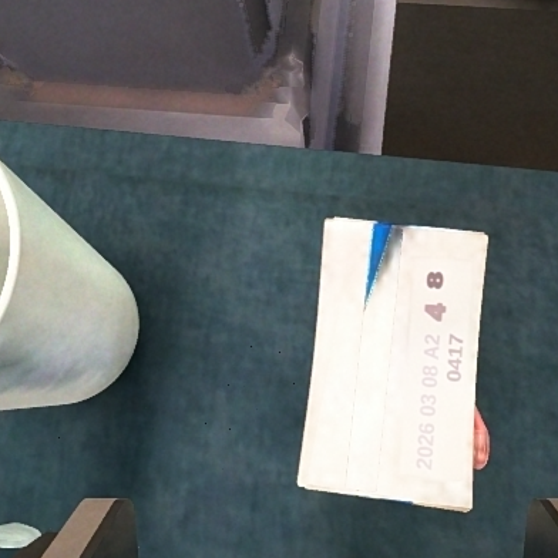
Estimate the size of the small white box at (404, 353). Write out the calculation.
Physical span ≈ 6.3 cm
Edge pixels: (389, 500), (418, 226)
Span in pixels = √((418 − 389)² + (500 − 226)²) = 276 px
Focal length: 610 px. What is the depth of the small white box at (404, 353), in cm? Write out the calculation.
Distance from the camera = focal length × physical span / span in pixels = 610 × 6.3 / 276 = 13.9 cm
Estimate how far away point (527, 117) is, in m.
0.36
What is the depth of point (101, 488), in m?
0.24
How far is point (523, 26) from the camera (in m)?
0.28
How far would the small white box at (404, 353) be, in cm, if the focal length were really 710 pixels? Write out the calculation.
Distance from the camera = focal length × physical span / span in pixels = 710 × 6.3 / 276 = 16.2 cm
